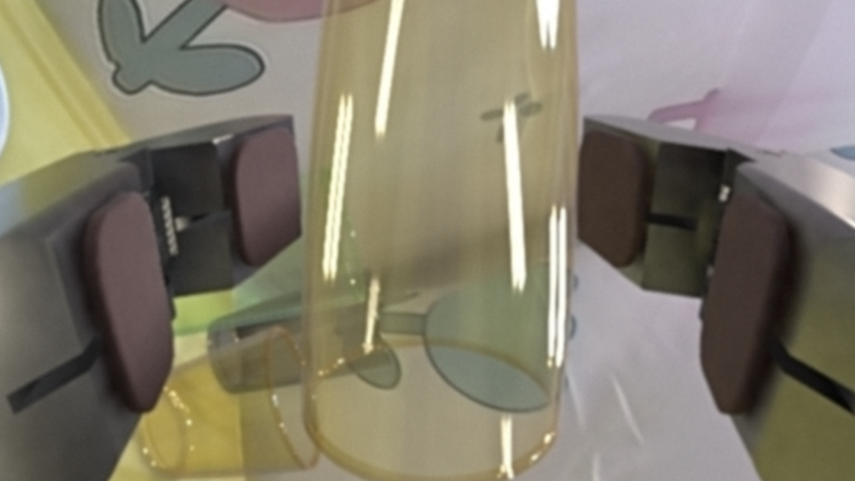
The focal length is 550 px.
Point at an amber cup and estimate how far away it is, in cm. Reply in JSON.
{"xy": [428, 109], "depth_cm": 10.5}
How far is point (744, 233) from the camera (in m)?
0.066
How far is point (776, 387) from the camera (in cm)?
5.7
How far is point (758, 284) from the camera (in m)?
0.060
